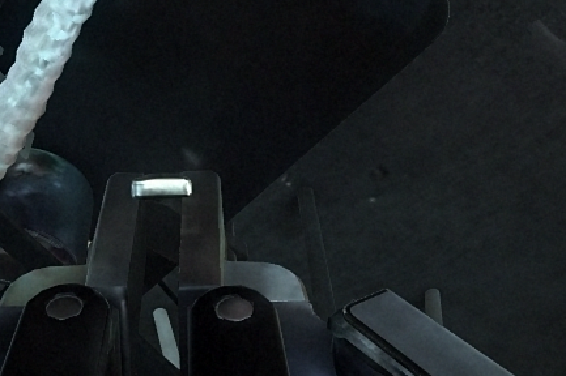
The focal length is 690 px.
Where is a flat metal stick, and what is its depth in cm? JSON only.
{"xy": [156, 189], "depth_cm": 12.1}
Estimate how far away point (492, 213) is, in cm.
141.9
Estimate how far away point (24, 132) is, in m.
0.219
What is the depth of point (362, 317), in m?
0.086
